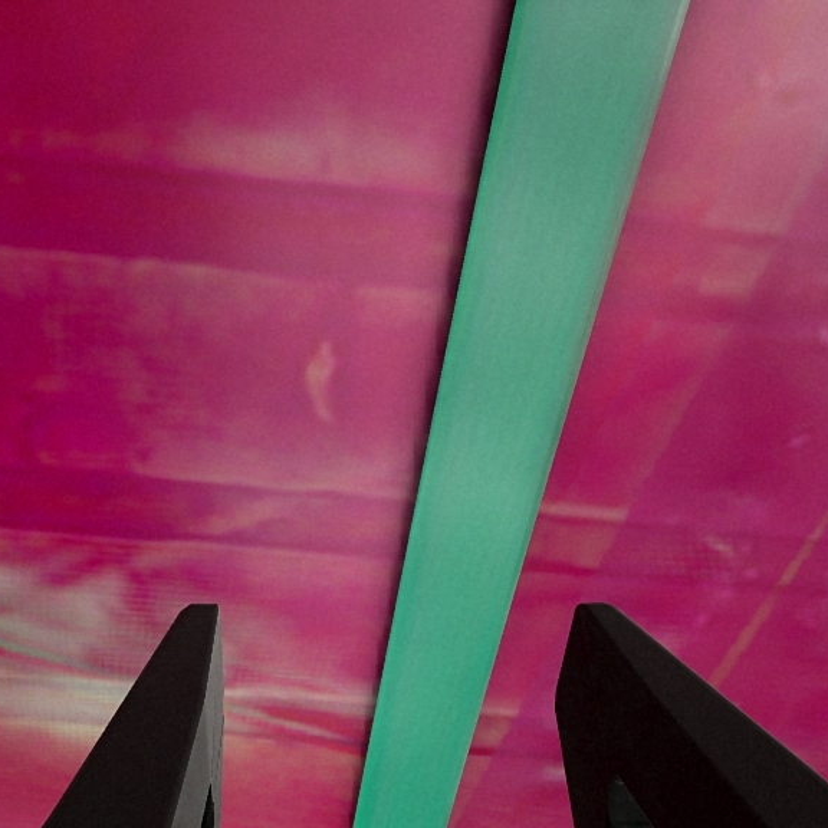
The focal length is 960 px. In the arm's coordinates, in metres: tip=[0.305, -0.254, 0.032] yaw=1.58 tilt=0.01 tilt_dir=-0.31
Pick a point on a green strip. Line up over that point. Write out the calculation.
Green strip: pixel (522, 227)
Where the gripper would land: (368, 447)
Offset right in the picture: about 0.014 m
Offset up in the picture: about 0.030 m
Picture right, in the arm's axes = (cos(yaw), sin(yaw)) = (cos(1.58), sin(1.58)) = (-0.009, 1.000)
Picture up, in the arm's axes = (-sin(yaw), cos(yaw)) = (-1.000, -0.009)
Move = offset right * picture right + offset up * picture up = 0.014 * (-0.009, 1.000) + 0.030 * (-1.000, -0.009) = (-0.030, 0.014) m
New position = tip + move = (0.305, -0.254) + (-0.030, 0.014) = (0.275, -0.240) m
Distance to move = sqrt((-0.030)^2 + 0.014^2) = 0.033 m
Already lined up (within 0.02 m)? 0.033 >= 0.02, so no
